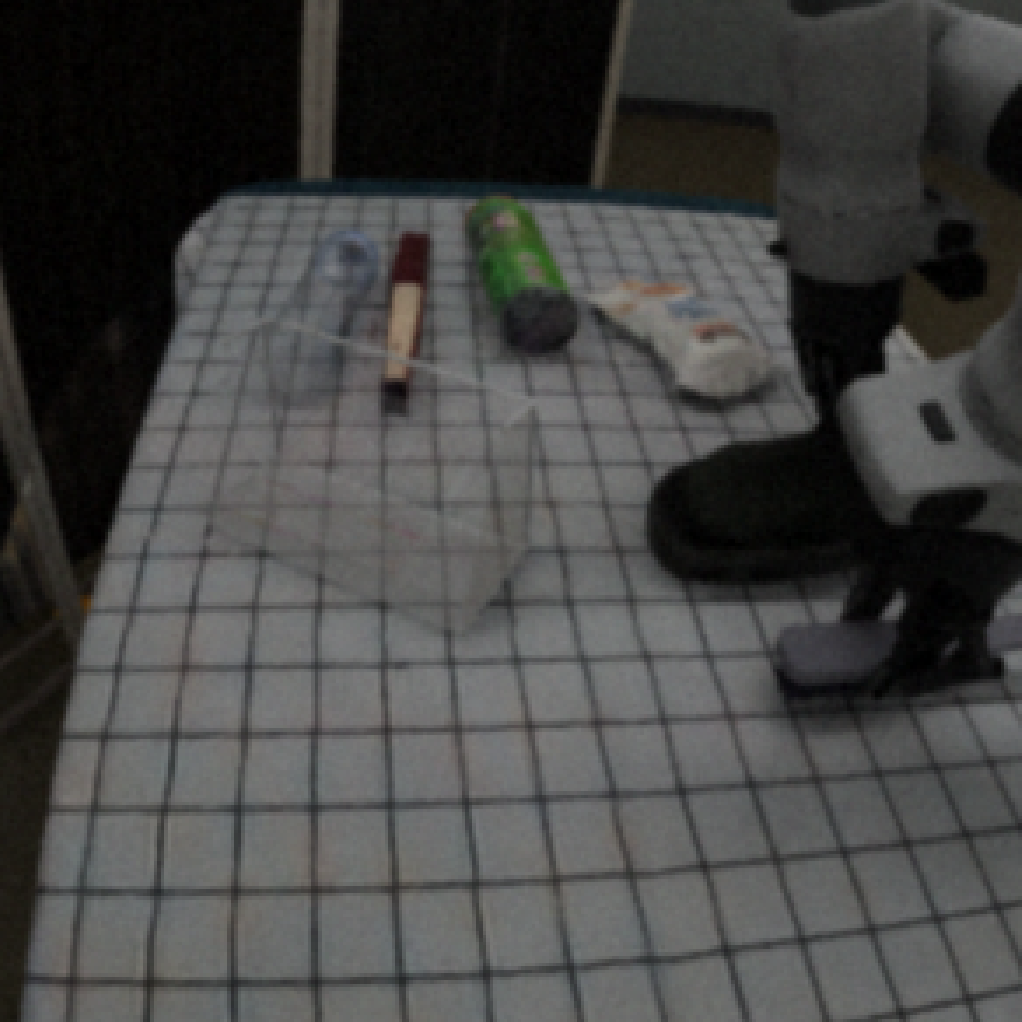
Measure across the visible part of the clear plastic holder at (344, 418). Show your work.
Real span ≈ 14.0 cm
Edges: (333, 580), (403, 357)
Span in the image = √((403 − 333)² + (580 − 357)²) = 234 px
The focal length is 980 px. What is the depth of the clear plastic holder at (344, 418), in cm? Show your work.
Distance = focal length × real span ÷ span in the image = 980 × 14.0 ÷ 234 = 58.6 cm
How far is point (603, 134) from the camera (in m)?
1.595
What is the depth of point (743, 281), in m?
0.980
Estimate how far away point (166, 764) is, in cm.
46.3
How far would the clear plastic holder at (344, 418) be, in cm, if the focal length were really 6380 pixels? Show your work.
Distance = focal length × real span ÷ span in the image = 6380 × 14.0 ÷ 234 = 381.7 cm
